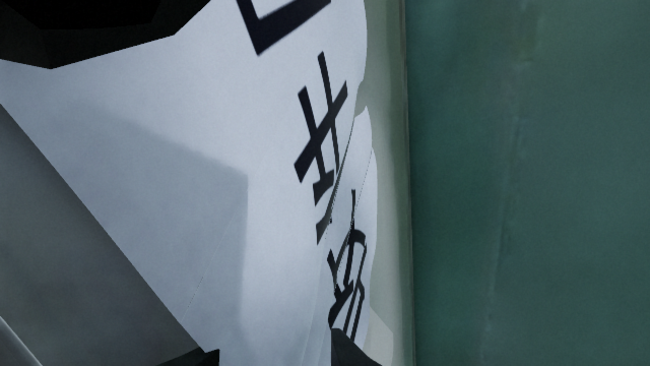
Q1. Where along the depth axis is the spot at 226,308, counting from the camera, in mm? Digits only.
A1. 89

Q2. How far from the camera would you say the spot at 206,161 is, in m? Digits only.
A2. 0.084

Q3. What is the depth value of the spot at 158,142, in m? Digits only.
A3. 0.072

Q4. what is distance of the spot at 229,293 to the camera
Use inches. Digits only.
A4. 3.6

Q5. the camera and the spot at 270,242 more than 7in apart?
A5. Nope.

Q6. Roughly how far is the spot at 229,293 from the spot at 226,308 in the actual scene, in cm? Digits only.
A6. 0.4

